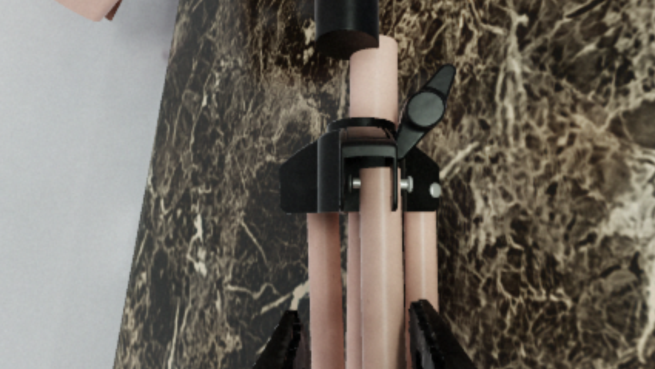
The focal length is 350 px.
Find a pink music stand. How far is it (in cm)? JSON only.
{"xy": [349, 164], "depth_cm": 11.5}
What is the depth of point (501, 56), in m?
0.148
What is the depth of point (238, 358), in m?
0.213
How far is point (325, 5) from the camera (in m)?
0.120
